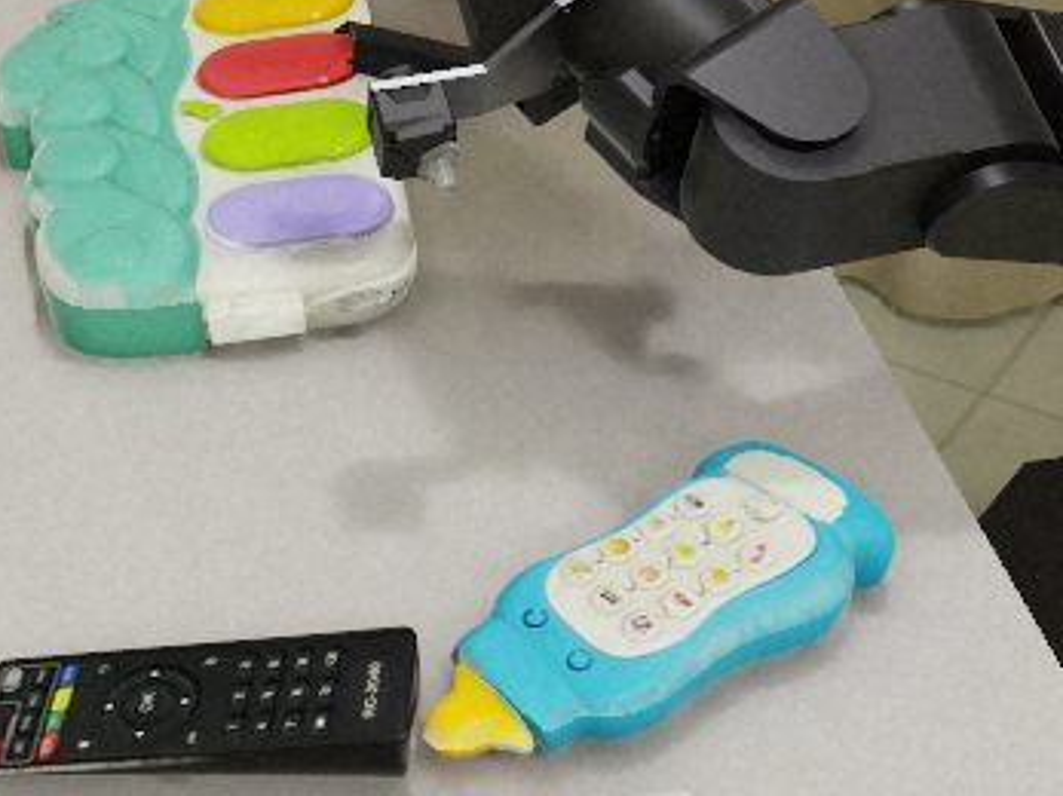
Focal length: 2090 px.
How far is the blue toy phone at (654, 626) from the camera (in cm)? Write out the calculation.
Physical span ≈ 6.1 cm
Edges: (598, 535), (697, 694)
Apparent span = sqrt((697 - 598)^2 + (694 - 535)^2) = 187 px
Depth = focal length * physical span / apparent span = 2090 * 6.1 / 187 = 68.2 cm
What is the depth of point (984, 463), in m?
1.89
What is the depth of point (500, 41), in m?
0.74
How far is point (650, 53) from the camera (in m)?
0.68
